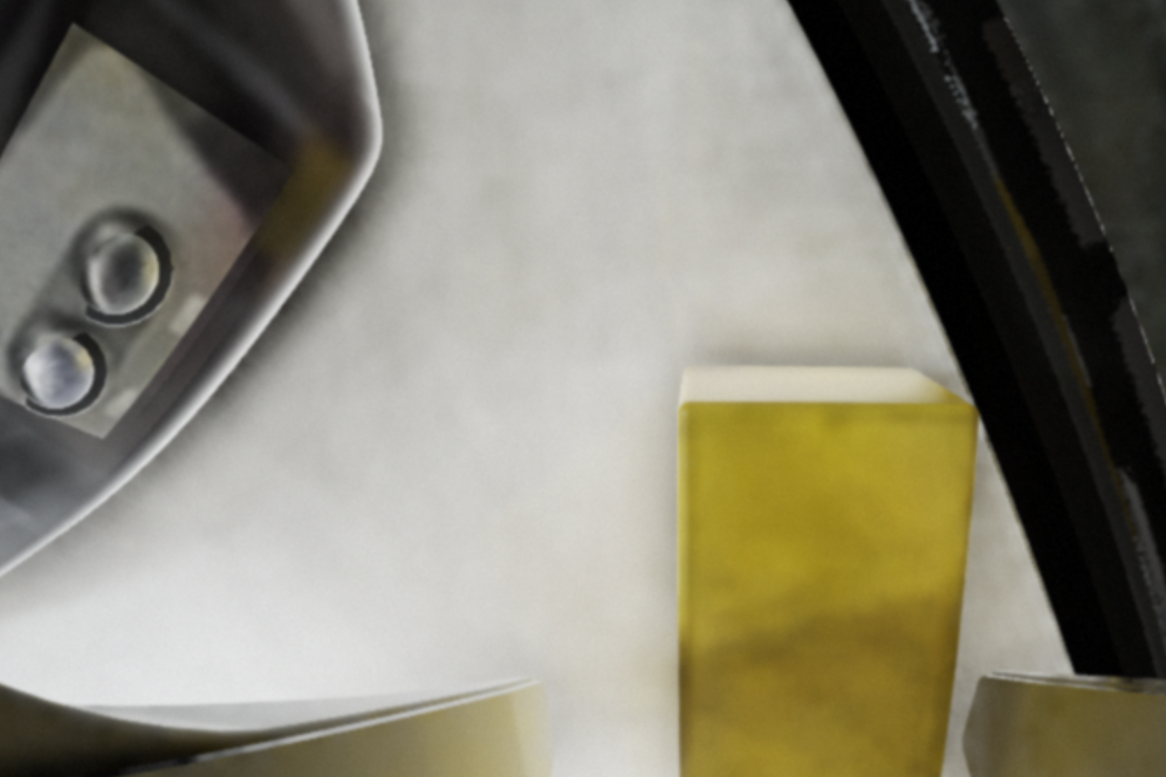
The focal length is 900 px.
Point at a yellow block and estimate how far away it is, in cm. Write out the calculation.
Pixel: (857, 515)
Opposite edges: (677, 702), (950, 702)
Size in the image = 950 - 677 = 273 px
Physical size: about 2.7 cm
Depth = focal length * physical size / size in the image = 900 * 2.7 / 273 = 8.9 cm
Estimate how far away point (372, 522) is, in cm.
11.0
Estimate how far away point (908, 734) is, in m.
0.087
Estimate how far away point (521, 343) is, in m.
0.105
